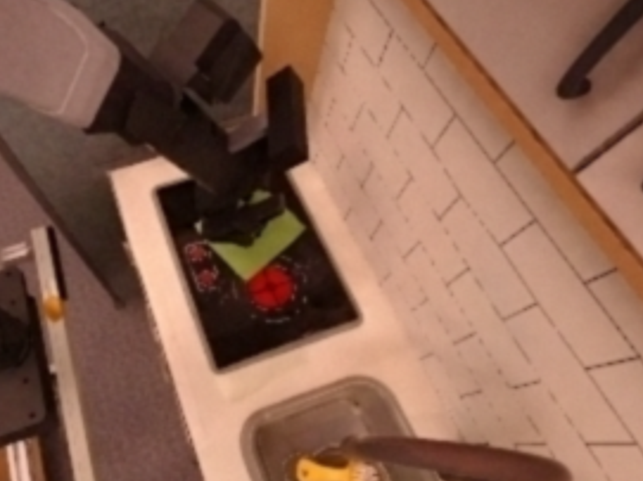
Prompt: Say the depth of the green cloth @ 266,242. I need it in millimeters. Reply in plain English.
Response: I'd say 509 millimeters.

Prompt: Can you tell how far the yellow utensil @ 357,477 is from the camera, in millimeters? Reply in plain English.
Response: I'd estimate 441 millimeters.

Prompt: Give me the range from the camera to the spot at 340,69. I need it in millimeters. Reply in plain English.
Response: The camera is 476 millimeters from the spot at 340,69.

Prompt: closer to camera: the spot at 65,197 or the spot at 290,337? Reply in plain English.
Response: The spot at 290,337 is in front.

Prompt: Give the depth of the spot at 456,273 relative to the camera. I need it in millimeters. Reply in plain English.
Response: It's 399 millimeters away.

Prompt: From the camera's point of view, which is nearer: the spot at 570,122 or the spot at 326,437? Reply in plain English.
Response: It's the spot at 570,122.

Prompt: i need the depth for the spot at 558,266
I need it in millimeters. Reply in plain English.
Response: The camera is 313 millimeters from the spot at 558,266.

